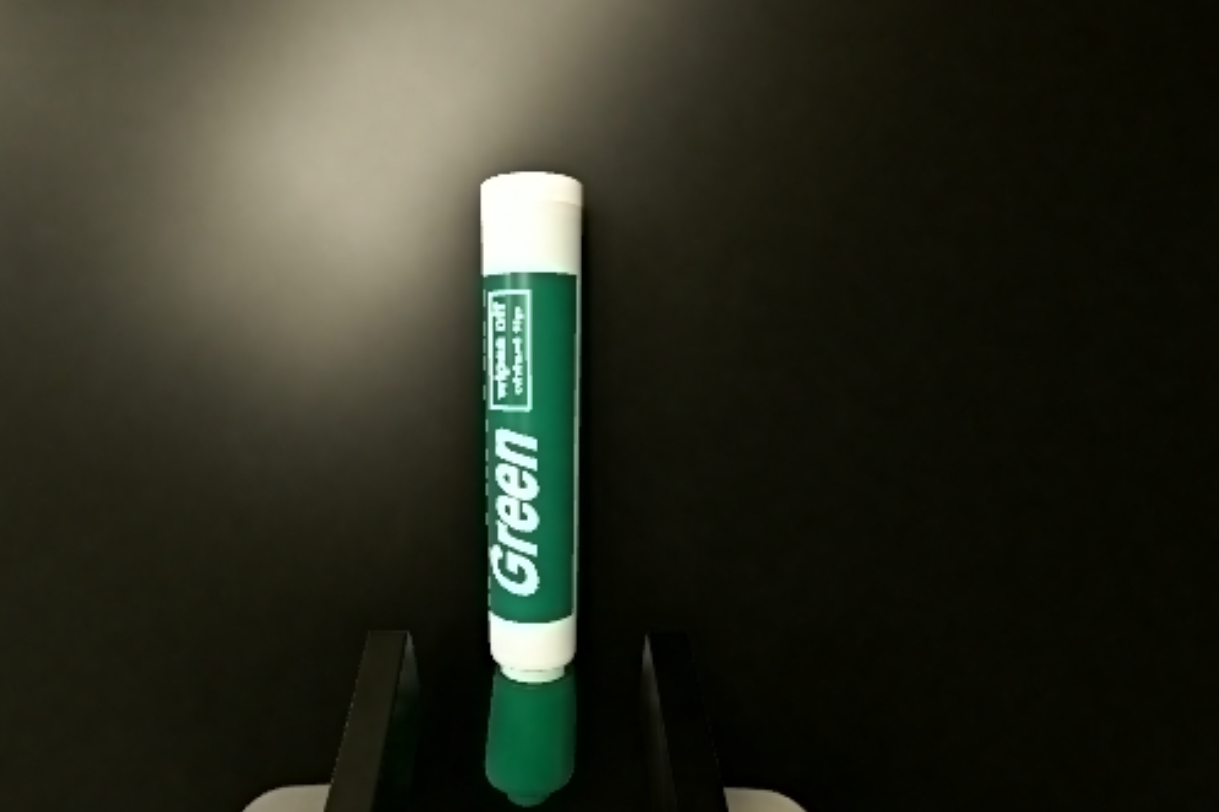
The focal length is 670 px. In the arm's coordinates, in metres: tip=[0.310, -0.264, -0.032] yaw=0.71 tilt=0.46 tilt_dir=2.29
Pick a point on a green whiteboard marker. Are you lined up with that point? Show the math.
Green whiteboard marker: pixel (521, 484)
Going straight down, the gripper lands at: (529, 645)
Offset right in the image ~ -0.002 m
Offset up in the image ~ 0.031 m
Image right, in the arm's axes = (cos(yaw), sin(yaw)) = (cos(0.71), sin(0.71)) = (0.758, 0.652)
Image up, in the arm's axes = (-sin(yaw), cos(yaw)) = (-0.652, 0.758)
Move = offset right * image right + offset up * image up = -0.002 * (0.758, 0.652) + 0.031 * (-0.652, 0.758) = (-0.022, 0.022) m
New position = tip + move = (0.310, -0.264) + (-0.022, 0.022) = (0.288, -0.242) m
Length of the move = sqrt((-0.022)**2 + 0.022**2) = 0.031 m
Lined up (within 0.02 m)? 0.031 >= 0.02, so no
